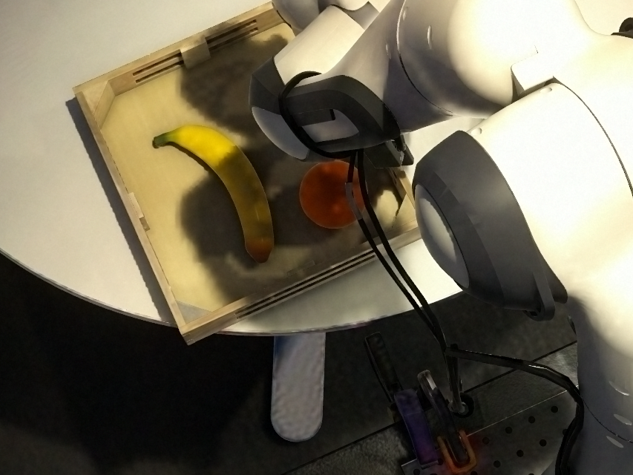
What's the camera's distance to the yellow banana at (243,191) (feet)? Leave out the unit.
5.2
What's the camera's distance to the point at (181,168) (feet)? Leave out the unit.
5.4
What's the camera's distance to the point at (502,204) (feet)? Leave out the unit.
2.8
